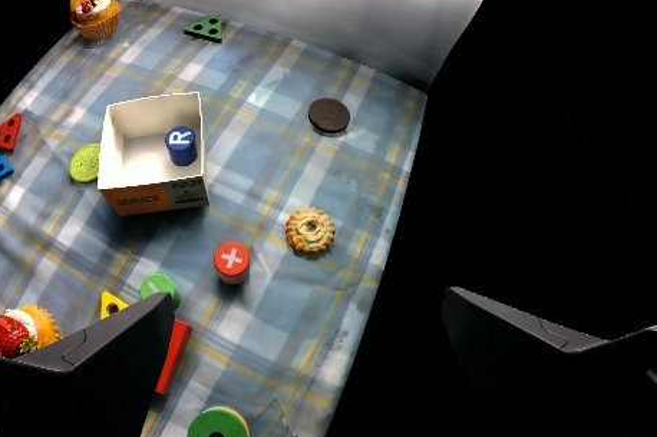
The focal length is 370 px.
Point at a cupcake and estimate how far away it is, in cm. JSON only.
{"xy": [101, 13], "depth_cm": 35.2}
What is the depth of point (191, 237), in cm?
31.3
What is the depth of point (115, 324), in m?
0.078
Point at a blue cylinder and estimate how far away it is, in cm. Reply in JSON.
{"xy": [175, 138], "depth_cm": 31.0}
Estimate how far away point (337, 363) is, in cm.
29.0
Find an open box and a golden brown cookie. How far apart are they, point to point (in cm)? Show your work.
Open box: pixel (147, 126), depth ≈ 32.9 cm
Golden brown cookie: pixel (306, 229), depth ≈ 31.7 cm
Offset across the image ≈ 18.5 cm
Depth offset = 32.9 - 31.7 = 1.2 cm
Distance = √(offset across the image² + depth offset²) = √(18.5² + 1.2²) = 18.5 cm
